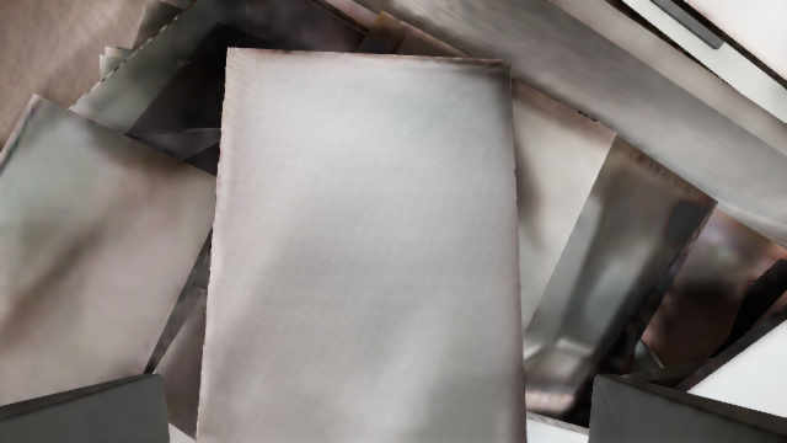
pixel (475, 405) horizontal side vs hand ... right
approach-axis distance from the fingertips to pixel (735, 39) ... 82mm
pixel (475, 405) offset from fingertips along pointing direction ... 9mm
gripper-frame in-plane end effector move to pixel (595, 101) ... 44mm to the right; 52mm up
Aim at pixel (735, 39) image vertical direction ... up
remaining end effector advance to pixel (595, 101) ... 26mm
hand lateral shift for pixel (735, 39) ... 115mm to the right
